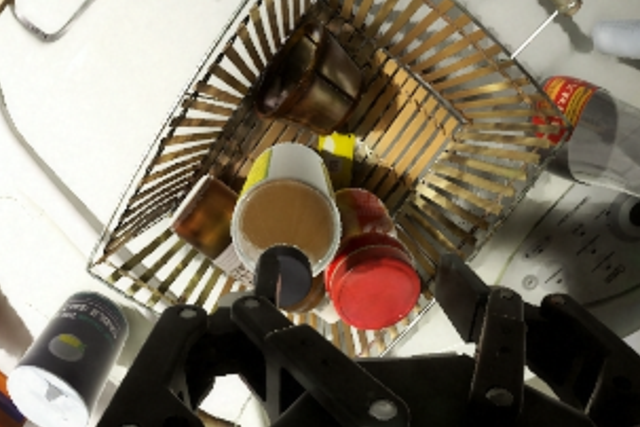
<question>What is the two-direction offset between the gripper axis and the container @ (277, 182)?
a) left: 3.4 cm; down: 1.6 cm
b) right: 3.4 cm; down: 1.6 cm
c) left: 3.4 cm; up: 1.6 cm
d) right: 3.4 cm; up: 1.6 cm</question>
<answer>c</answer>
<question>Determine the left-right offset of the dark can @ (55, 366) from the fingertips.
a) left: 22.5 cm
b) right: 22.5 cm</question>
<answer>a</answer>
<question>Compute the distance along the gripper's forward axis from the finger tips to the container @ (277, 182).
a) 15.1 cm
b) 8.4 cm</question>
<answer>b</answer>
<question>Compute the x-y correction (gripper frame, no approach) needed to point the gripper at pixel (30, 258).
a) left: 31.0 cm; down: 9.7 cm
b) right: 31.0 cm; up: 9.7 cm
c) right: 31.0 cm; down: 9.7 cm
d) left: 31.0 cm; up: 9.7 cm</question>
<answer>a</answer>
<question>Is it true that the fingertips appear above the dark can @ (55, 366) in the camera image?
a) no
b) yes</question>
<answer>b</answer>
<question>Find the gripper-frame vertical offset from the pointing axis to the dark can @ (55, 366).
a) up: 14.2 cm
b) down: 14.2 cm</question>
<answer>b</answer>
